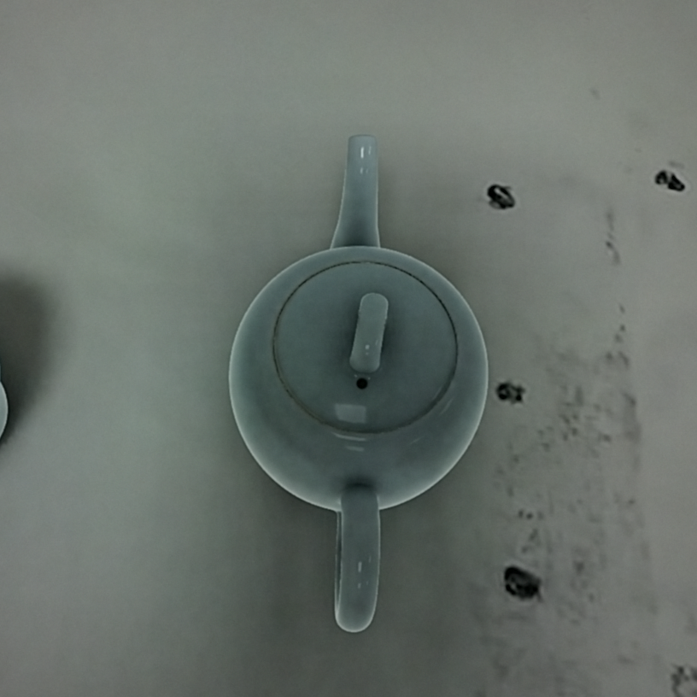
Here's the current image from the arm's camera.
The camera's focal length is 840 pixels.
<question>Using depth, how far is the pale blue porcelain teapot located at (309,467) from the surface at (352,237)? Report lengths in cm.</question>
<answer>7.5 centimetres.</answer>
<question>Does the camera see the pale blue teaware located at (342,336) from a shorter distance than the surface at (22,124)? Return a boolean.</question>
<answer>True</answer>
<question>How much distance separates the camera from the pale blue porcelain teapot located at (309,467)? Report lengths in cm.</question>
<answer>20.8 centimetres.</answer>
<question>Straight-line distance, the pale blue teaware located at (342,336) to the surface at (28,593)? Report lengths in cm.</question>
<answer>13.7 centimetres.</answer>
<question>The surface at (440,665) is less than 10 centimetres from camera, true? Return a boolean.</question>
<answer>False</answer>
<question>What's the range from the camera to the surface at (604,404)? Report lengths in cm.</question>
<answer>28.7 centimetres.</answer>
<question>Tell me which of the surface at (131,45) and the surface at (352,237) is more distant from the lens.</question>
<answer>The surface at (131,45).</answer>
<question>Depth estimate for the surface at (28,593), please. Report lengths in cm.</question>
<answer>26.0 centimetres.</answer>
